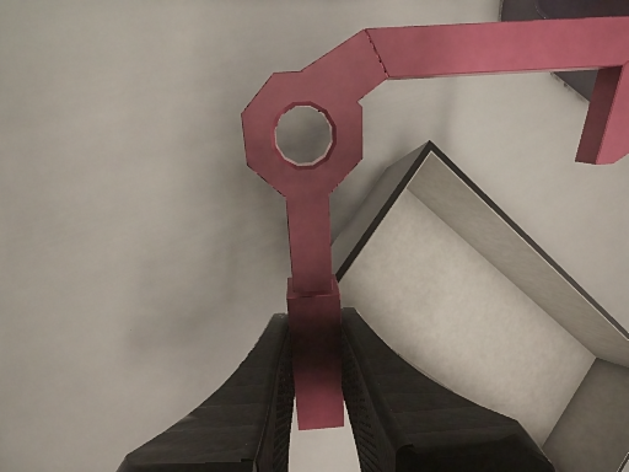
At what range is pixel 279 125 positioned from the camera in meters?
0.181

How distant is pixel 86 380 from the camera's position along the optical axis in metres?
0.167

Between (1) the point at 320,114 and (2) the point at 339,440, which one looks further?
(2) the point at 339,440

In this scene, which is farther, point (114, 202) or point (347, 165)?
point (114, 202)

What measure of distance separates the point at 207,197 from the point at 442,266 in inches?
5.69

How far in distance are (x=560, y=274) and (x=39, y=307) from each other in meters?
0.264

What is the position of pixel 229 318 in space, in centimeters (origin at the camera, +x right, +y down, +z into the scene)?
(-4.6, 4.5, 18.3)

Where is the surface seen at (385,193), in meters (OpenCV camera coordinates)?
(0.034, -0.020, 0.164)

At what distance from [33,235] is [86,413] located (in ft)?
0.298

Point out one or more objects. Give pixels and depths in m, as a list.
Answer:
- pink angled bar (380, 60): 0.083 m

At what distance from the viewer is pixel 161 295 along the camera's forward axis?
17.3cm

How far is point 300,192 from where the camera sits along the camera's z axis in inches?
3.64

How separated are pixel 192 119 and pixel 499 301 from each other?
0.217 meters

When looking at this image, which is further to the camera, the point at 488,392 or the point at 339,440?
the point at 488,392

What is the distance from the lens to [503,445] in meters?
0.047

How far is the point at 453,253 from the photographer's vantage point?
21.1 centimetres

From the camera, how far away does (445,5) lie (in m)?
0.200

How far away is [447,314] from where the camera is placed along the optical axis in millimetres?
214
